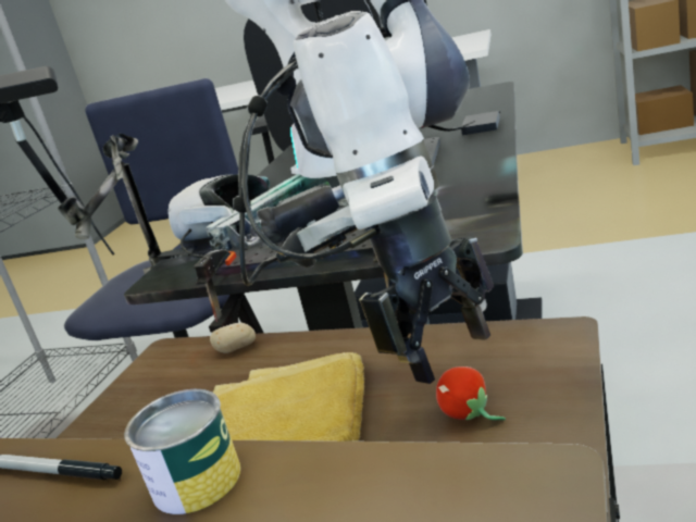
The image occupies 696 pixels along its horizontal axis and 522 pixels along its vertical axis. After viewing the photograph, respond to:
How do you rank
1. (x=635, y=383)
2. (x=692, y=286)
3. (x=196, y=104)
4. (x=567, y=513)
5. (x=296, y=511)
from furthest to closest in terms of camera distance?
(x=692, y=286)
(x=196, y=104)
(x=635, y=383)
(x=296, y=511)
(x=567, y=513)

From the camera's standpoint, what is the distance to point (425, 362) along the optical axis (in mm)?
660

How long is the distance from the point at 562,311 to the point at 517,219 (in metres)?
1.360

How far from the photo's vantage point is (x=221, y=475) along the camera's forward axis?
46.6 cm

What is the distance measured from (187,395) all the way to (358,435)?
0.251 m

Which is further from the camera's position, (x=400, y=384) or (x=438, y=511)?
(x=400, y=384)

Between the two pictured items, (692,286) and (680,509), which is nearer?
(680,509)

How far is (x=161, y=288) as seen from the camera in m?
1.045

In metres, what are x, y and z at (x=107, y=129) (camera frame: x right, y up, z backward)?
(-0.717, 0.390, -2.061)

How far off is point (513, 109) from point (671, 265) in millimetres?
1085

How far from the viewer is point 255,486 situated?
472 mm

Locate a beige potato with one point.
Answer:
[238,338]

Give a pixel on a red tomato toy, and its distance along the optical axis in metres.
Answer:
[460, 404], 0.674 metres

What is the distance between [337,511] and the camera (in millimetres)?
433

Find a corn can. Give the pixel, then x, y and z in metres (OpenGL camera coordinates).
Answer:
[193,439], at (-0.100, -0.115, -0.446)

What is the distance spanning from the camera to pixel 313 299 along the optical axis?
3.502 ft

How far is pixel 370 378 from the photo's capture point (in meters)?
0.807

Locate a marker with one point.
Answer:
(15, 462)

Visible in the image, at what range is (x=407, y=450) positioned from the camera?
47.1cm

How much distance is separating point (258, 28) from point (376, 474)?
2131 mm

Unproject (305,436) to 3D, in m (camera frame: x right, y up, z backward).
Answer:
(-0.043, -0.175, -0.691)
